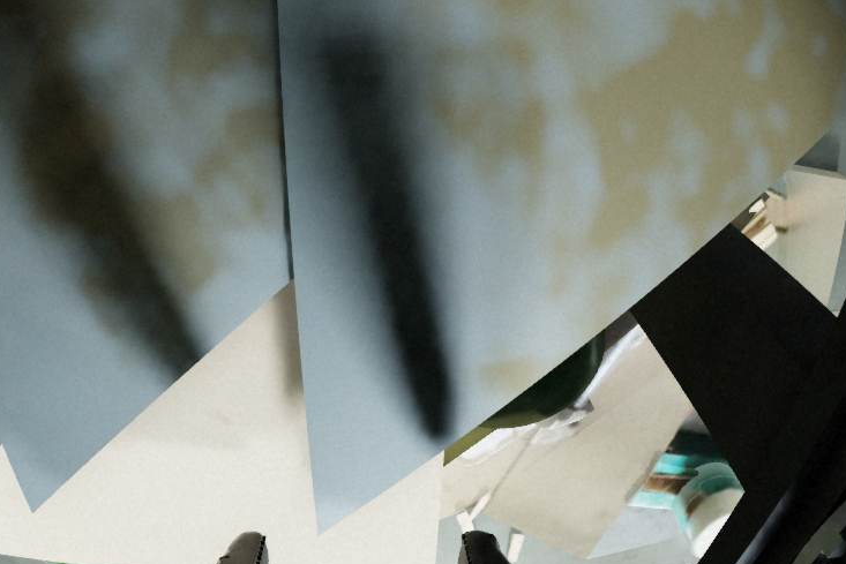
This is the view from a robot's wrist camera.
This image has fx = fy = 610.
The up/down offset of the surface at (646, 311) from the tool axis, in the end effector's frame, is 3.6 centimetres down.
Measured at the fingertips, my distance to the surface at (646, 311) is 18.8 centimetres.
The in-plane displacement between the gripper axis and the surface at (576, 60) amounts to 2.5 centimetres right and 7.6 centimetres up.
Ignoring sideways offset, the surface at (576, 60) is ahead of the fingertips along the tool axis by 1.0 centimetres.
